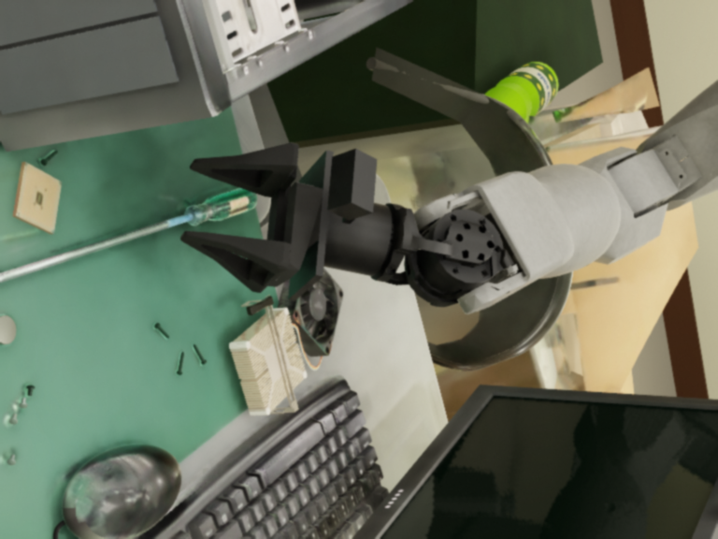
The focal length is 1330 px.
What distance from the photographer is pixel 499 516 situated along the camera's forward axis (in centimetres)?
114.1

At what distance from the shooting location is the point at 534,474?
1200mm

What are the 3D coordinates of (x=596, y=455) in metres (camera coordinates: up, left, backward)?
(-0.170, -0.218, -1.217)

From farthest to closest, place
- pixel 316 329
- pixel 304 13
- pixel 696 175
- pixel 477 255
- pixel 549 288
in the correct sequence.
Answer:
pixel 549 288 > pixel 696 175 > pixel 316 329 > pixel 304 13 > pixel 477 255

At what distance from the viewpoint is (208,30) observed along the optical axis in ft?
2.761

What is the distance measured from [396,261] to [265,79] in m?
0.198

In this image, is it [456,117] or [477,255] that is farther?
[456,117]

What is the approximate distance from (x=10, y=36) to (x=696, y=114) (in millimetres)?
799

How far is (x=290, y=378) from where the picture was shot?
1.181 metres

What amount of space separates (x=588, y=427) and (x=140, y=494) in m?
0.482

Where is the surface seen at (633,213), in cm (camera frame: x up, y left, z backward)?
(5.7, -27.9, -135.5)

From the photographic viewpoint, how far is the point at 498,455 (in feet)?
4.084

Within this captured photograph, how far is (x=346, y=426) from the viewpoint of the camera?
125.2 cm

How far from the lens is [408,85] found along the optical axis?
5.578 ft

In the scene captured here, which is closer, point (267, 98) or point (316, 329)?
point (316, 329)

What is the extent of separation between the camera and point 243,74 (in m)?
0.874

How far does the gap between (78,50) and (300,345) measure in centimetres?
43.4
